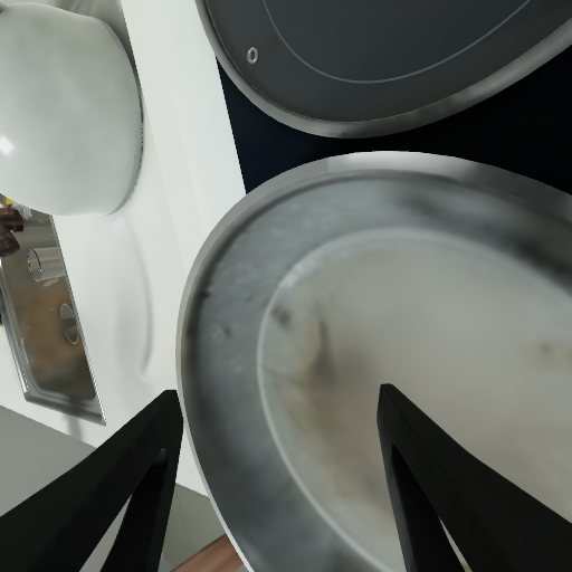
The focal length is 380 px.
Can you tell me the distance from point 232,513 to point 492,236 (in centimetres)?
21.5

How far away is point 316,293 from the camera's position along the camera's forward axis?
207 mm

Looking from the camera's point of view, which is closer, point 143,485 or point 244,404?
point 143,485

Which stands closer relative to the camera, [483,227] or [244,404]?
[483,227]

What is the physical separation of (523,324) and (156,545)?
0.141 metres

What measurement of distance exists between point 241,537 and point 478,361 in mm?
177

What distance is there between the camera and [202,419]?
9.50 inches

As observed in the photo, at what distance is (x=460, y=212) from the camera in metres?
0.140

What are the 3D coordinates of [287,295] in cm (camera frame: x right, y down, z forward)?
(0.1, 0.6, 22.1)

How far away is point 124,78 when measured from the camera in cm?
33.9

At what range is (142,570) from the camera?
0.261ft

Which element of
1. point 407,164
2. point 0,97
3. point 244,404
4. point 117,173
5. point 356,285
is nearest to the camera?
point 407,164

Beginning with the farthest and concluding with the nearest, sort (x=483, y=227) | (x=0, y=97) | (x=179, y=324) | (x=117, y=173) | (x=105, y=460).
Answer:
(x=117, y=173) → (x=0, y=97) → (x=179, y=324) → (x=483, y=227) → (x=105, y=460)

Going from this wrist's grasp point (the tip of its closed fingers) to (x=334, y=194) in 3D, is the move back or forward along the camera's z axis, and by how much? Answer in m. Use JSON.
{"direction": "forward", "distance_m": 0.051}

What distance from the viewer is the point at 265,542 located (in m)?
0.231

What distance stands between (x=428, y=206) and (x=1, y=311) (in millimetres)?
992

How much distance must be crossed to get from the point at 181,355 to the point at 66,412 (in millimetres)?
597

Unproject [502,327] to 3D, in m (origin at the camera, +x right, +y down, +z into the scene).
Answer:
(0.086, 0.017, 0.150)

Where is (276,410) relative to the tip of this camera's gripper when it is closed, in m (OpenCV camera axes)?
(-0.004, 0.049, 0.143)

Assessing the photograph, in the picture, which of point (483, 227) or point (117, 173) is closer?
point (483, 227)

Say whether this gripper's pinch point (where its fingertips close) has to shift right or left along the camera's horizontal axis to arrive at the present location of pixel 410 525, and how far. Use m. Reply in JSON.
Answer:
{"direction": "right", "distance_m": 0.029}

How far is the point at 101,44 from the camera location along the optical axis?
1.091 ft

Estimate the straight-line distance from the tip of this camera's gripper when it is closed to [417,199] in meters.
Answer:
0.092

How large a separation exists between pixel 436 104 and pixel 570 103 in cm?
4.4

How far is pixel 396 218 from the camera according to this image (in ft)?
0.544

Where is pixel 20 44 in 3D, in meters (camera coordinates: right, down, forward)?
(-0.208, -0.190, 0.297)

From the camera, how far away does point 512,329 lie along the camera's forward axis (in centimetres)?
14.8
